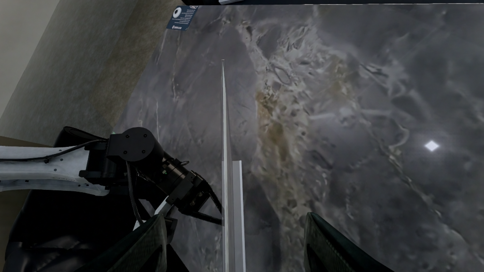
Pixel (446,149), left or right of the fingertips, and how much? -> 30.3 cm to the right.
how far forward along the gripper's pointing direction is pixel (148,130) relative to the finger tips -> 25.5 cm more.
How far does the hand have to reach forward to get level with pixel (446,149)? -> Around 21.1 cm forward.
Needed: the hand-frame displacement taking the fingertips to pixel (295,248). -> To get to pixel (295,248): 10.4 cm to the right, 27.4 cm down and 21.4 cm forward.
Relative to the TCP, is pixel (148,130) off to the right? True or false? -> False
